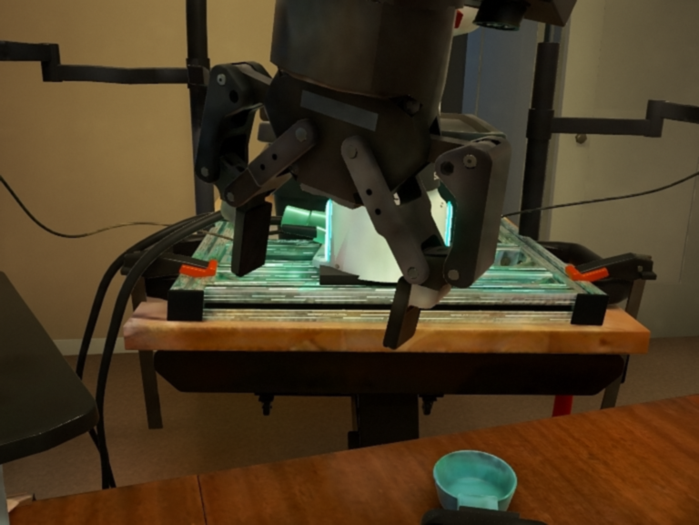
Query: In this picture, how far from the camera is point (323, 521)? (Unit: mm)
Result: 520 mm.
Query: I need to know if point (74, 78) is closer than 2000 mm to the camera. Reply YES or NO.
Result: YES.
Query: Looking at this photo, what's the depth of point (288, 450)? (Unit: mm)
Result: 1994 mm.
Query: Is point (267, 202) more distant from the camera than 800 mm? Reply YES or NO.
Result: NO.
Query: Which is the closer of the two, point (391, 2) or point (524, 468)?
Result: Point (391, 2).
